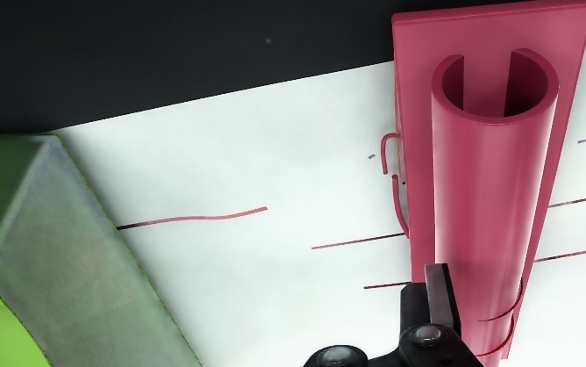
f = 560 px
camera to the surface at <536, 34> distance pls
Answer: 118 mm.
what depth is the surface at <108, 197> at
Answer: 186 mm.
The surface at <306, 269> closer than 360 mm to the lens?
Answer: Yes.
How far is the surface at <536, 34> located from the surface at <422, 233>?
Answer: 80 mm.
